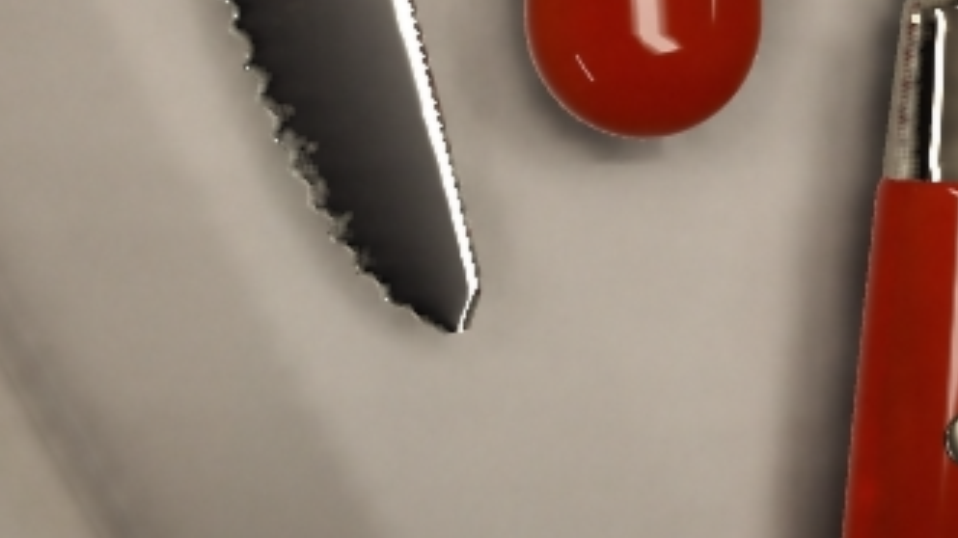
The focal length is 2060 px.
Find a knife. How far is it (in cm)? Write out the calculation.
Position in the image: (360, 134)
Endpoints: (275, 143), (439, 103)
Size in pixels = √((439 - 275)² + (143 - 103)²) = 169 px
True size ≈ 1.3 cm
Depth = focal length · true size / size in pixels = 2060 · 1.3 / 169 = 15.8 cm
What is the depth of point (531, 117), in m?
0.17
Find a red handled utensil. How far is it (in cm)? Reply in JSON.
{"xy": [947, 475], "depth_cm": 16.7}
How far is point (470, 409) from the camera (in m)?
0.17
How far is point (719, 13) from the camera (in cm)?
15.7
